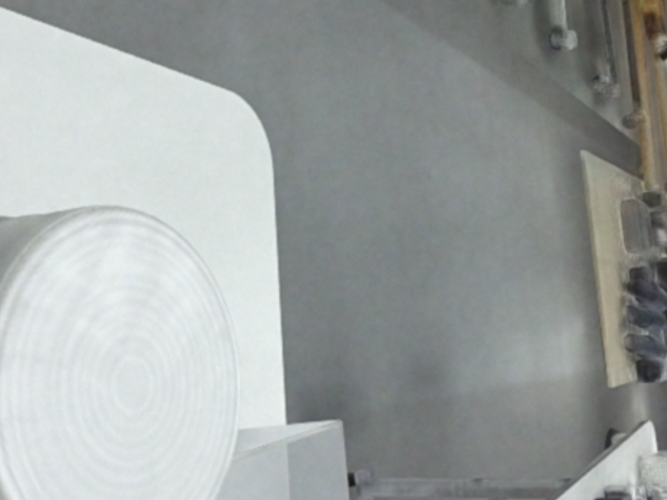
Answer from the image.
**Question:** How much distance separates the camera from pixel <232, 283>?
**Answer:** Its depth is about 19.9 in.

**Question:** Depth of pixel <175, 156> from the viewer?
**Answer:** That's 18.7 in.

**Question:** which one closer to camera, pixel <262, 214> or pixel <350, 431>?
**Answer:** Pixel <262, 214> is nearer.

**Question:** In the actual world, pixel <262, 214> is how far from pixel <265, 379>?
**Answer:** Just about 3.9 in.

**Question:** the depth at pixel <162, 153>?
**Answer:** The camera is 18.4 in from pixel <162, 153>.

